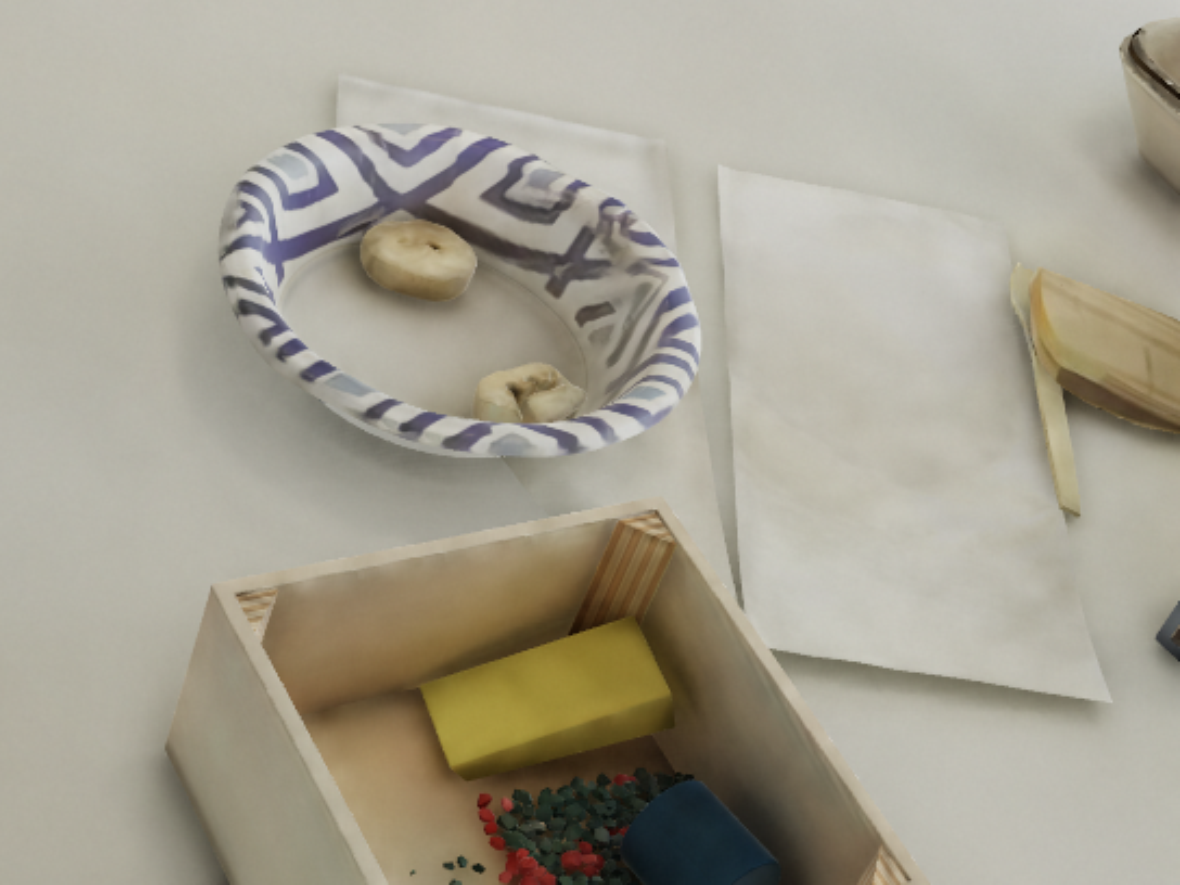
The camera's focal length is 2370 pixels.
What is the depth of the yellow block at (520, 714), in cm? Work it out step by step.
True size ≈ 6.0 cm
Endpoints: (440, 741), (659, 669)
Size in the image = √((659 - 440)² + (741 - 669)²) = 231 px
Distance from the camera = focal length · true size / size in the image = 2370 · 6.0 / 231 = 61.6 cm
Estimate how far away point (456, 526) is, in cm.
69.2
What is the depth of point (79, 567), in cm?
64.2
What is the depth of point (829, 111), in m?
0.917
